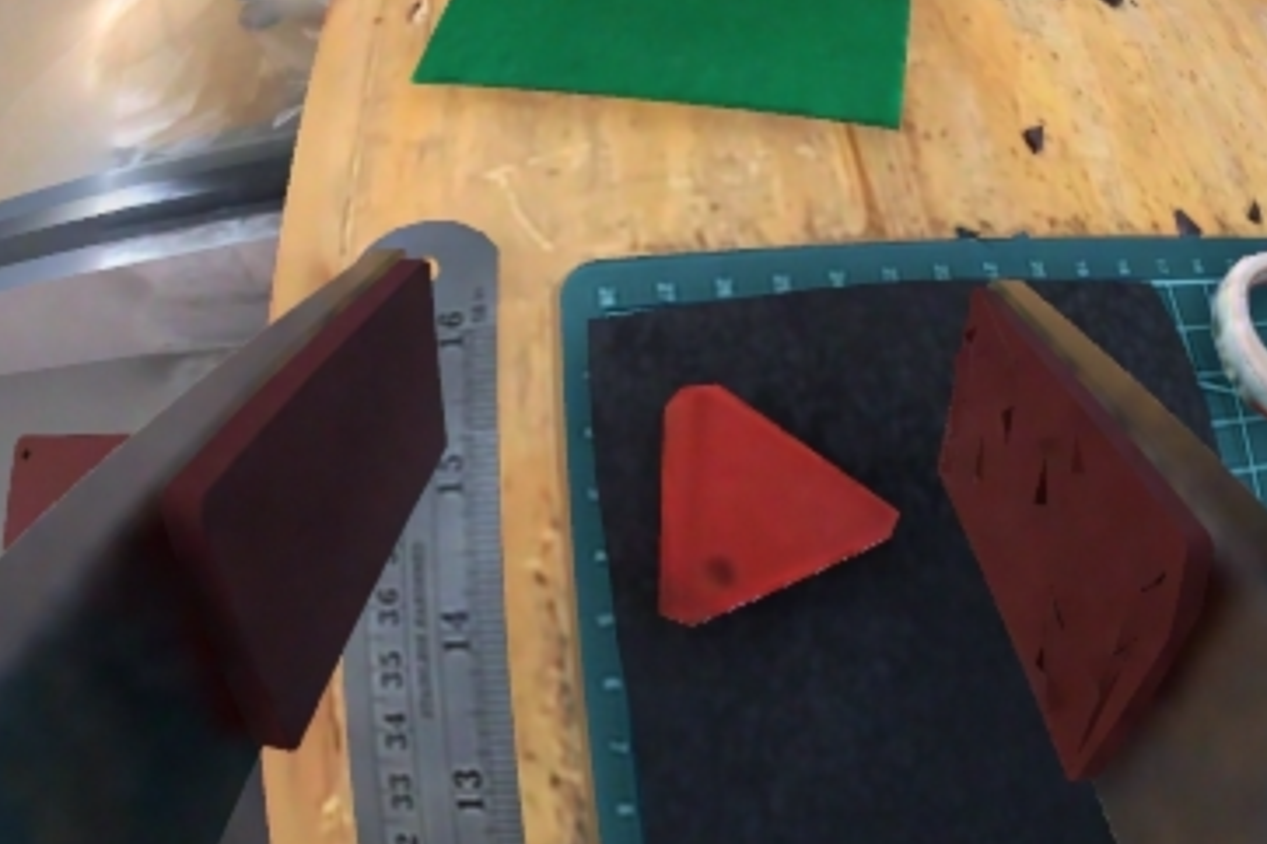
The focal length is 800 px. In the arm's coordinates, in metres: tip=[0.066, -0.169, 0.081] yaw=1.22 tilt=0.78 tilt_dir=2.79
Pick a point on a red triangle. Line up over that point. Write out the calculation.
Red triangle: pixel (750, 541)
Where the gripper would land: (688, 463)
Offset right in the image ≈ 0.010 m
Offset up in the image ≈ -0.011 m
Image right, in the arm's axes = (cos(yaw), sin(yaw)) = (cos(1.22), sin(1.22)) = (0.344, 0.939)
Image up, in the arm's axes = (-sin(yaw), cos(yaw)) = (-0.939, 0.344)
Move = offset right * image right + offset up * image up = 0.010 * (0.344, 0.939) + (-0.011) * (-0.939, 0.344) = (0.014, 0.006) m
Goal = tip + move = (0.066, -0.169) + (0.014, 0.006) = (0.080, -0.163) m
Distance to move = sqrt(0.014^2 + 0.006^2) = 0.015 m
Lined up before moving (within 0.02 m)? 0.015 < 0.02, so yes
